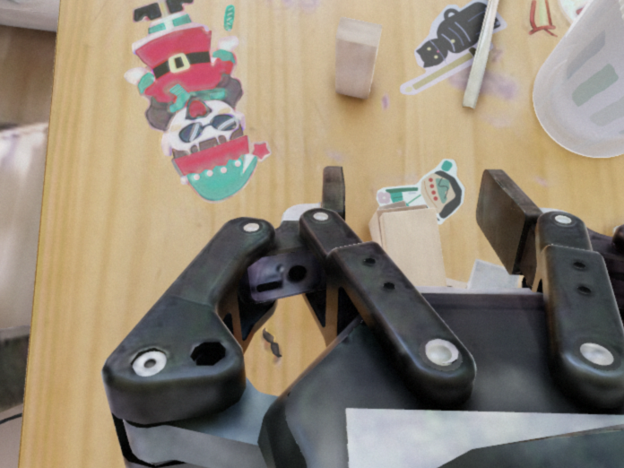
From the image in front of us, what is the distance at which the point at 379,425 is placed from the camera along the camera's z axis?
6.9cm

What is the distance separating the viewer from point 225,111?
12.82 inches

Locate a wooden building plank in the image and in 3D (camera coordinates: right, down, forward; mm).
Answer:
(354, 65), at (27, -106, 274)

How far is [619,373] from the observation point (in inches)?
2.78

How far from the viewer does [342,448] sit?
0.068 m

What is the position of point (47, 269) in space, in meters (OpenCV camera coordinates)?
(-0.183, 0.023, 0.321)

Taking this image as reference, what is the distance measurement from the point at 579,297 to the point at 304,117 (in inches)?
10.30

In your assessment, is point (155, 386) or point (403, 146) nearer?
point (155, 386)

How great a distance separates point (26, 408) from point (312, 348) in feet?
0.632

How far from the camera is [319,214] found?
122 mm

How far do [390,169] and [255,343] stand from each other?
151 mm

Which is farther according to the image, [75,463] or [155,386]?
[75,463]

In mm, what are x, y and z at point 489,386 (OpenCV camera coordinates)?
(30, 25, 77)

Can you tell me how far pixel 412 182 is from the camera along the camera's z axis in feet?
1.029

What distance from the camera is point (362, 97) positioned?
318 mm

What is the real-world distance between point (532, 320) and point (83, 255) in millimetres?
306

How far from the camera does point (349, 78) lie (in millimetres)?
293

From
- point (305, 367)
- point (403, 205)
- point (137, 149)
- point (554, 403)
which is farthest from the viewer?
point (137, 149)
